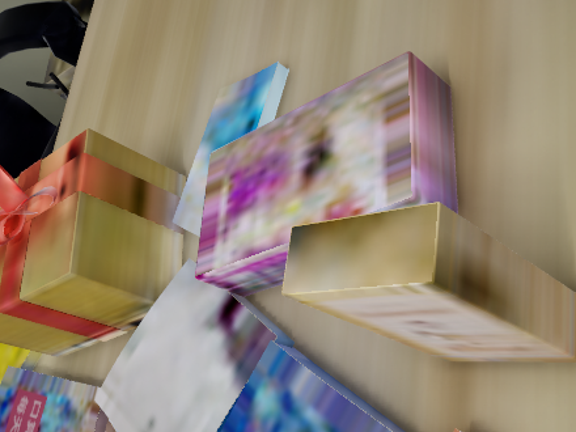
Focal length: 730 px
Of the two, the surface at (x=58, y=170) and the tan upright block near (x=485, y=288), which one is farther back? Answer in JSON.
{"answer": "surface at (x=58, y=170)"}
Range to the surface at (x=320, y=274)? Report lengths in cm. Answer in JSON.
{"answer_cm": 34.5}
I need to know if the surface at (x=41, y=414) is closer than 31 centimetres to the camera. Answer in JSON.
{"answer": false}
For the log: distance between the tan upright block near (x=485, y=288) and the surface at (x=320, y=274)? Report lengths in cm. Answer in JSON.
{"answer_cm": 7.6}
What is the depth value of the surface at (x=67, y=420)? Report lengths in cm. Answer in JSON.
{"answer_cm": 68.5}
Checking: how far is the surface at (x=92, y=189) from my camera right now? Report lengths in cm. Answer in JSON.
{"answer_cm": 62.9}
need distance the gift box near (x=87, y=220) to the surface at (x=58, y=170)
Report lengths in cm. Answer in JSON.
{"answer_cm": 7.3}
